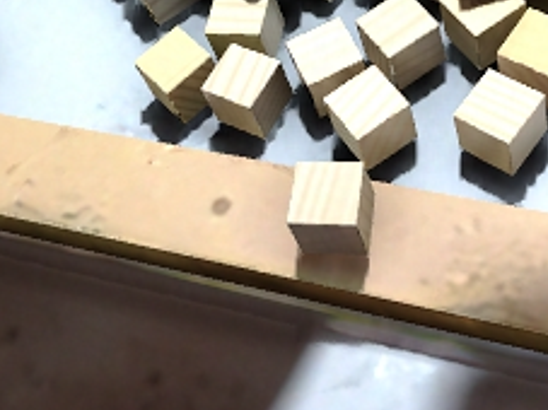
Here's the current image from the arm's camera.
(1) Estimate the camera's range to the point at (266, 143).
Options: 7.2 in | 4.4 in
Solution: 7.2 in
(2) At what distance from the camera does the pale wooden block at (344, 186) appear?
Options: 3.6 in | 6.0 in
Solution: 6.0 in
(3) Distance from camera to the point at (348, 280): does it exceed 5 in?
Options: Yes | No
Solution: Yes
